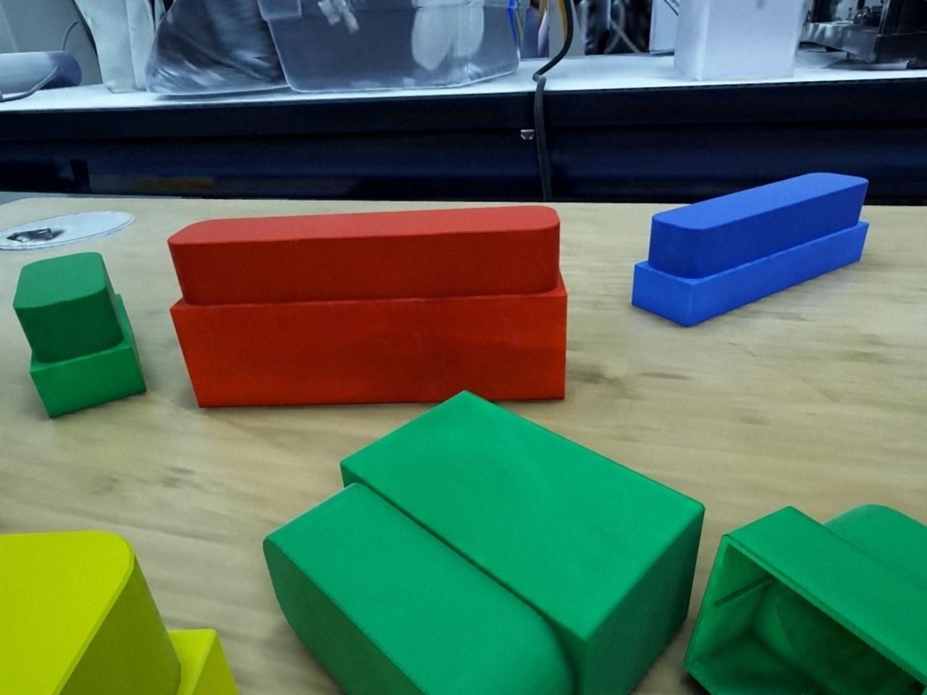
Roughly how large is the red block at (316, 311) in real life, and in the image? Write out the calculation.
Actual size ≈ 12.6 cm
Edge pixels: (171, 317), (566, 301)
Size in pixels = √((566 - 171)² + (317 - 301)²) = 395 px
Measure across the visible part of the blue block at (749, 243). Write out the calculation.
Actual size ≈ 4.9 cm
Edge pixels: (736, 192), (764, 297)
Size in pixels = √((764 - 736)² + (297 - 192)²) = 109 px
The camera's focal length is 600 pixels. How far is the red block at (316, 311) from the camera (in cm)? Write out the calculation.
Distance = focal length · actual size / size in pixels = 600 · 12.6 / 395 = 19.1 cm
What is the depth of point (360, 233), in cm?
18.2
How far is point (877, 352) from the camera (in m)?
0.22
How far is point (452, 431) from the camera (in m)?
0.14
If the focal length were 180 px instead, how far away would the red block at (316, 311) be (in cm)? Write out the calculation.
Distance = focal length · actual size / size in pixels = 180 · 12.6 / 395 = 5.7 cm
